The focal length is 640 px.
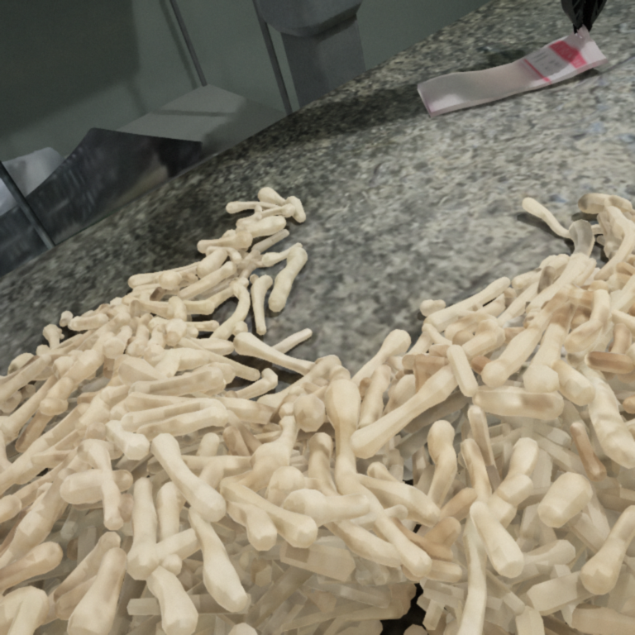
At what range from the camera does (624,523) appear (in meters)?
0.333

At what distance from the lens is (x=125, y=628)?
1.078 ft

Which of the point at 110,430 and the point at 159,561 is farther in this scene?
the point at 110,430

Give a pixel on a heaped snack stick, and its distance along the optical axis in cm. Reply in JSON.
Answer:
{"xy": [5, 396], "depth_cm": 53.0}

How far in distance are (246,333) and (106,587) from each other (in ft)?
0.868

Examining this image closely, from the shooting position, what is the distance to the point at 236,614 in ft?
1.041

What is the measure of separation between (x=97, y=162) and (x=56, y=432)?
0.997m

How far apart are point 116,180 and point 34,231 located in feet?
0.666

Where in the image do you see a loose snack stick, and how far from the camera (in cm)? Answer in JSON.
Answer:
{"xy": [261, 283], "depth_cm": 62.2}

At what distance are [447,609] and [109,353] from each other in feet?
1.053

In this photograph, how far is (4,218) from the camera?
4.204ft

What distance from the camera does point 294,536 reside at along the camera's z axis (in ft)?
0.992

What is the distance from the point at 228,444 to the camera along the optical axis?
1.278 ft

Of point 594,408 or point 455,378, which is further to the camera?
point 455,378

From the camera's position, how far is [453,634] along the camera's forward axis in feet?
1.094

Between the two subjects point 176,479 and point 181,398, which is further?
point 181,398

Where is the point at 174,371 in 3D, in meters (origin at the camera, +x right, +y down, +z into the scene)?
(-0.112, 0.042, 0.497)

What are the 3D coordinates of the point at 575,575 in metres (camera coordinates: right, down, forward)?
(0.132, 0.133, 0.329)

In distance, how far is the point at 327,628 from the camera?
0.351 m
